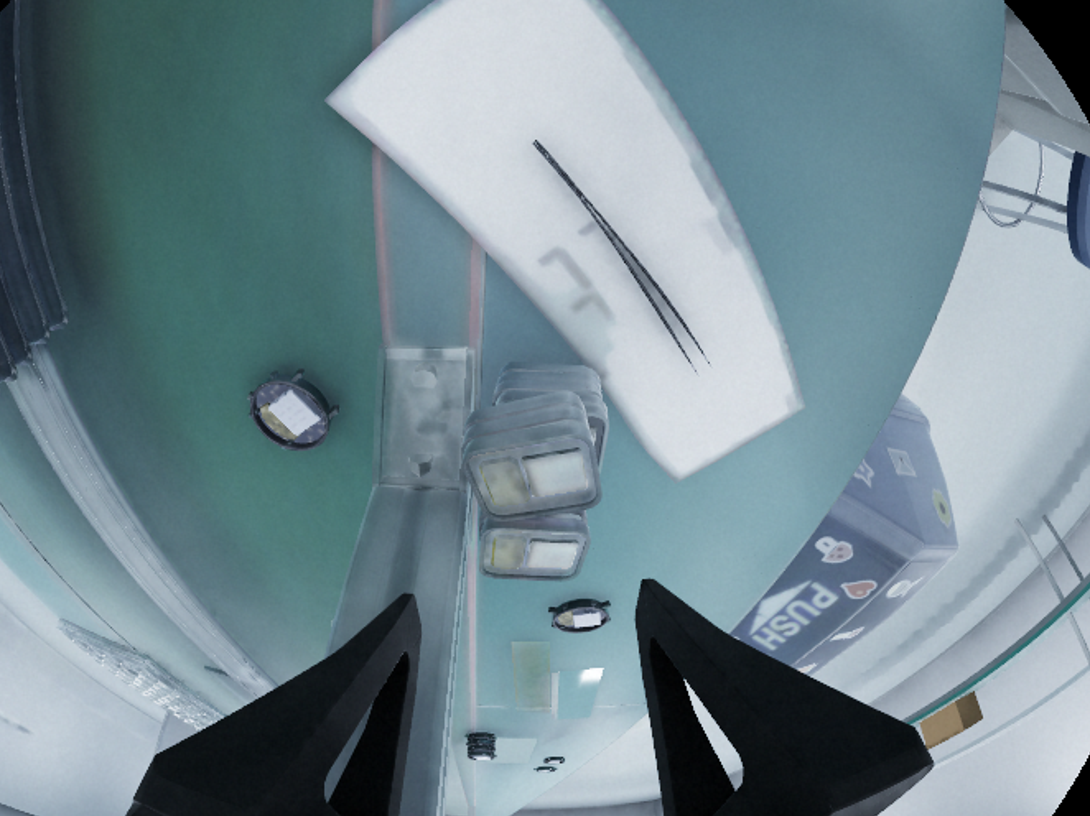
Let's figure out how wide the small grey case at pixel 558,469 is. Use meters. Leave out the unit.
0.044
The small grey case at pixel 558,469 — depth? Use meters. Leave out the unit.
0.150
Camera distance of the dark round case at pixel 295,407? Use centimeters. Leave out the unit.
19.9
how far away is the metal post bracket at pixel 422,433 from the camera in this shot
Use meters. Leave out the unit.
0.189
